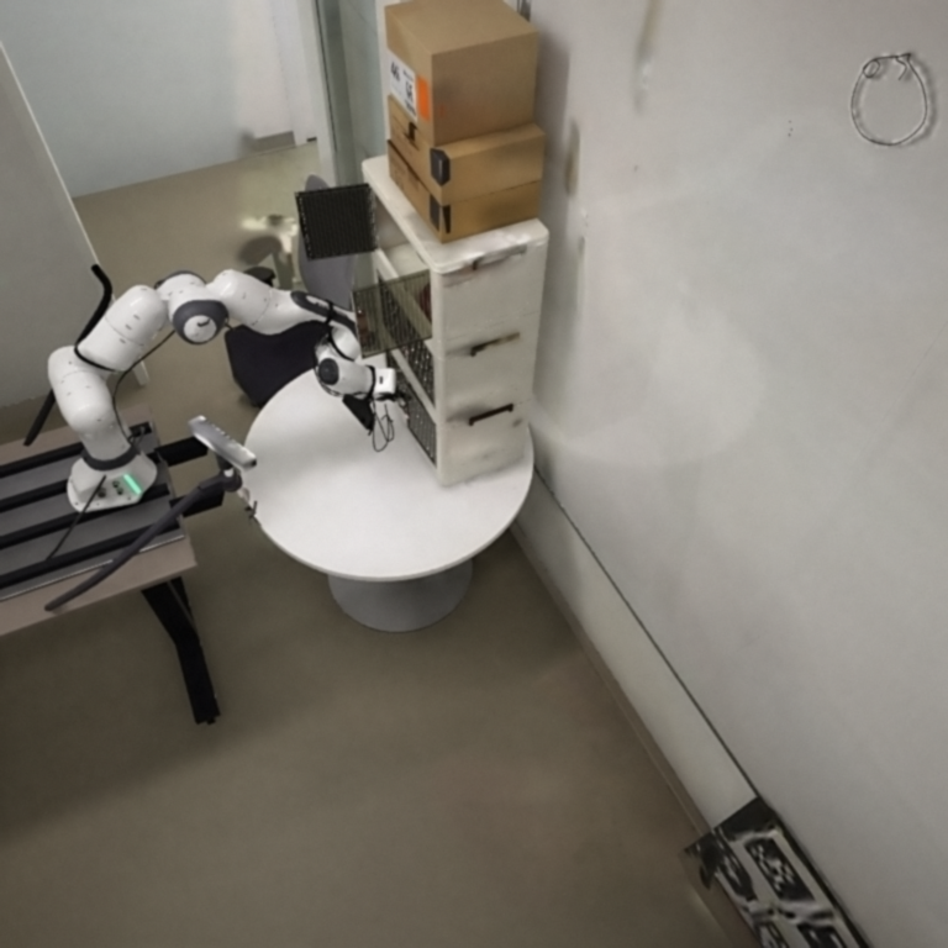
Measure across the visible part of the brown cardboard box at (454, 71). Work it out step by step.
Real span ≈ 33.1 cm
Endpoints: (388, 76), (536, 65)
Apparent span = sqrt((536 - 388)^2 + (76 - 65)^2) = 148 px
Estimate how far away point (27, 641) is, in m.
2.793
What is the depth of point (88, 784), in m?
2.498
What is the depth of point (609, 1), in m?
1.434
